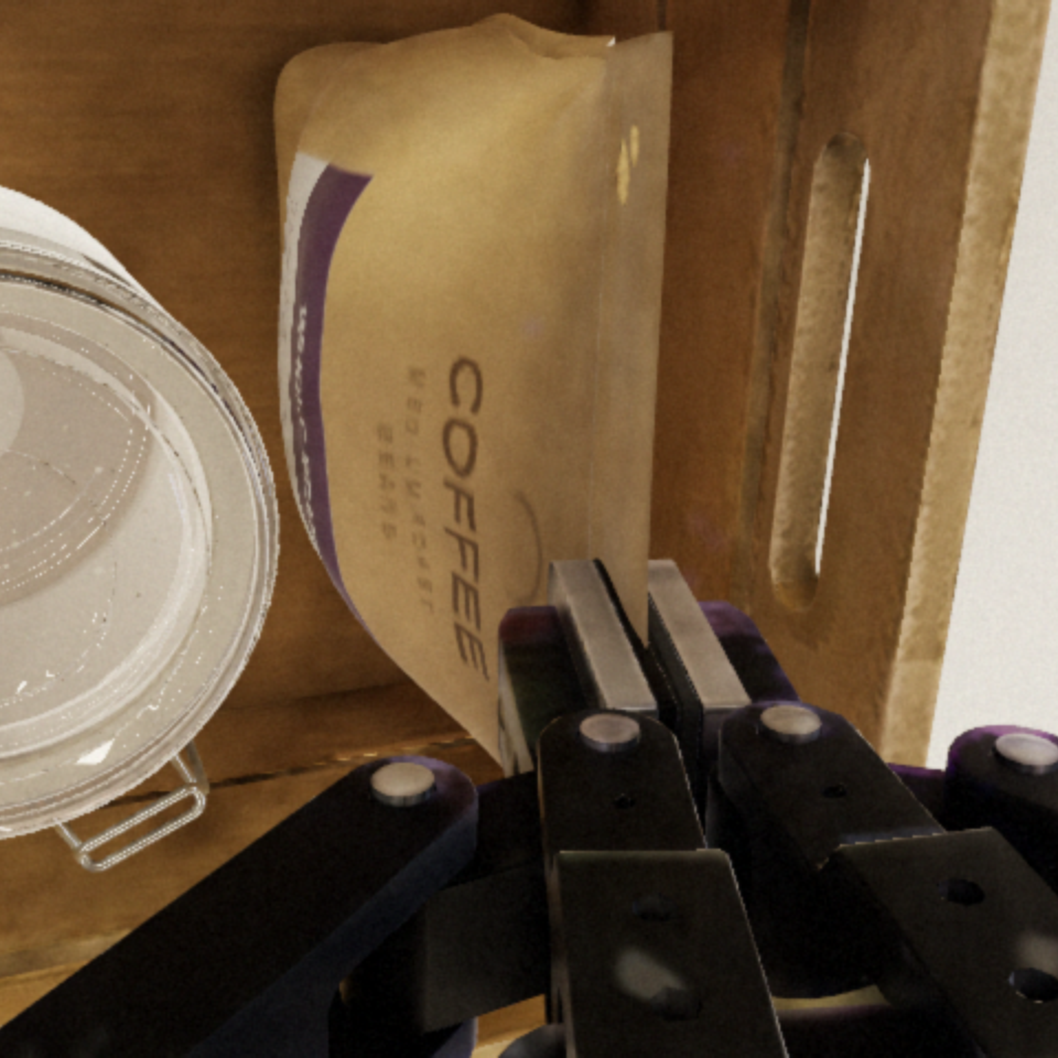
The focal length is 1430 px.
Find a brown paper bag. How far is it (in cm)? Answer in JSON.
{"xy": [481, 142], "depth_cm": 20.5}
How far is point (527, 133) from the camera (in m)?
0.197
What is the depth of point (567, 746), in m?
0.121
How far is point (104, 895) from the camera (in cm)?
27.8
